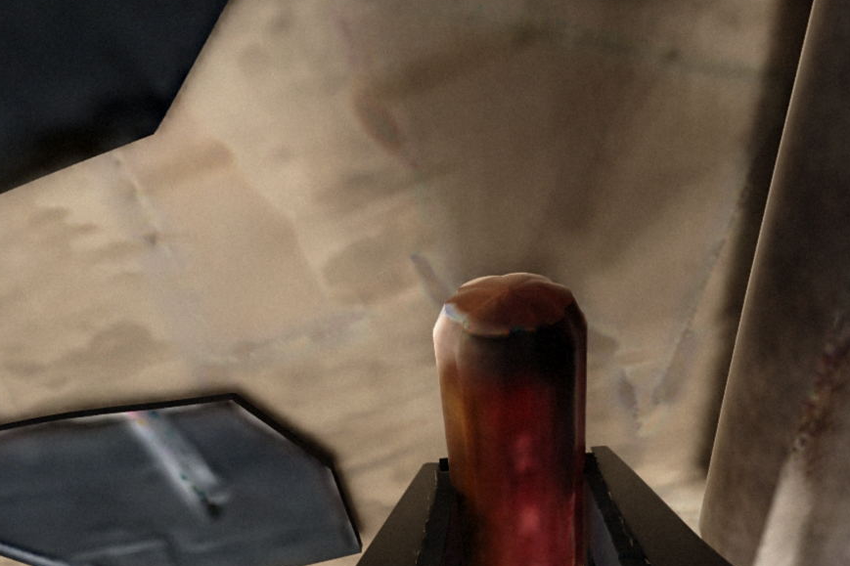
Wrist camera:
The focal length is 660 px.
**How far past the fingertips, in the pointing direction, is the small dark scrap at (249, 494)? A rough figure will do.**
0.03 metres.

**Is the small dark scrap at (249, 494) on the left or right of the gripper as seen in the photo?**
Left.

